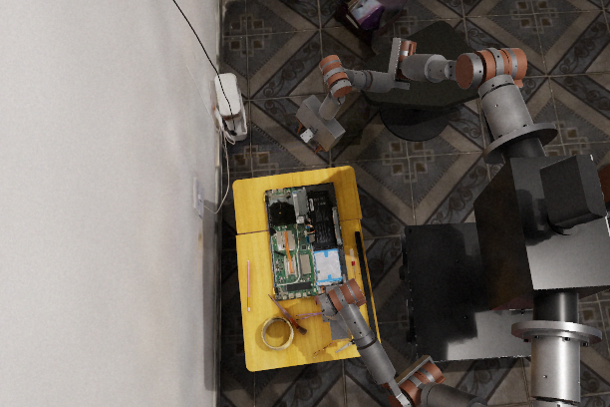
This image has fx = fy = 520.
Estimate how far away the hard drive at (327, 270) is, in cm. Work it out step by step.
Actual size ≈ 9.8 cm
Edges: (325, 250), (329, 282)
Size in the image = √((329 − 325)² + (282 − 250)²) = 32 px
Depth = focal length × actual size / size in the image = 520 × 9.8 / 32 = 159.2 cm
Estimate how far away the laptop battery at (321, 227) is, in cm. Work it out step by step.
Actual size ≈ 17.4 cm
Edges: (317, 193), (324, 247)
Size in the image = √((324 − 317)² + (247 − 193)²) = 54 px
Depth = focal length × actual size / size in the image = 520 × 17.4 / 54 = 167.6 cm
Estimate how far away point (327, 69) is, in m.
1.355
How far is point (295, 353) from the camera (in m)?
1.506
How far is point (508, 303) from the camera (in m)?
1.182
